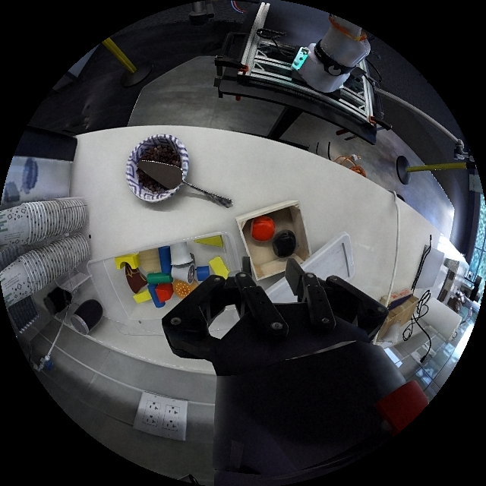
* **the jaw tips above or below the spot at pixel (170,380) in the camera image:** Above.
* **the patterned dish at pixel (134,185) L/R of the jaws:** Left.
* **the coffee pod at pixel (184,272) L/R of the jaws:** Left.
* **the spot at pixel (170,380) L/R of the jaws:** Left.
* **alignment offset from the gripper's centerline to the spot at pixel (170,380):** Left 0.214 m, then down 0.366 m.
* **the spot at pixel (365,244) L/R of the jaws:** Right.
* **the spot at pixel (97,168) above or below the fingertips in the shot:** Above.
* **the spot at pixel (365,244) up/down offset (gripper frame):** Down 0.064 m.
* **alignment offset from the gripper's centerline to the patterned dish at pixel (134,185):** Left 0.256 m, then up 0.098 m.
